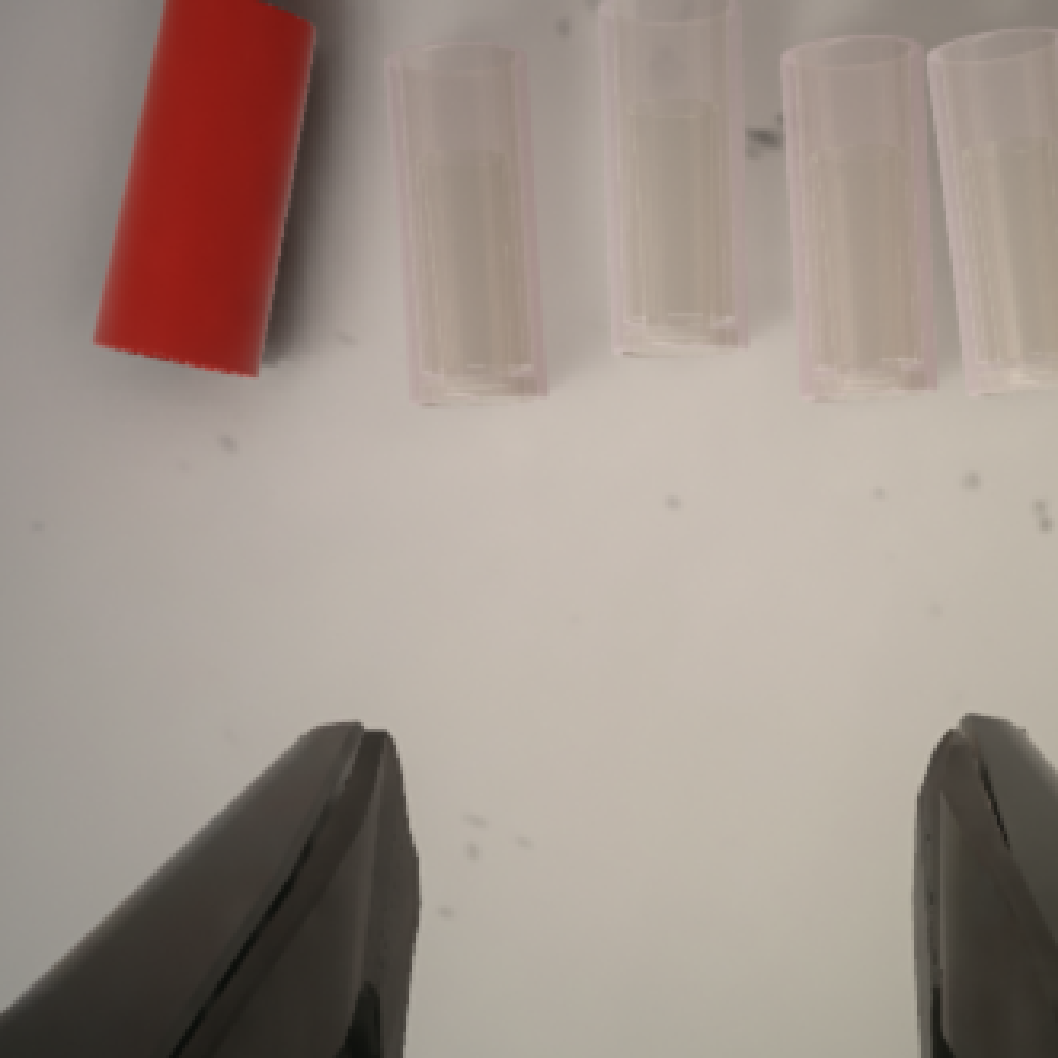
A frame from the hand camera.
Operator: I need the length of the clear pen cap at (842, 145). Use cm. Format: JSON
Robot: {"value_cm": 3.7}
Operator: need width of the clear pen cap at (842, 145)
Use cm. Format: JSON
Robot: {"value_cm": 1.5}
Operator: How far is the red pen cap at (231, 142) from the clear pen cap at (842, 145), in cm? Format: JSON
Robot: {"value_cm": 6.2}
Operator: Guess how far the clear pen cap at (842, 145) is from the lens. Use cm. Format: JSON
Robot: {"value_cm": 20.2}
Operator: Quick one: depth of the red pen cap at (231, 142), in cm? Format: JSON
Robot: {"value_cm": 20.1}
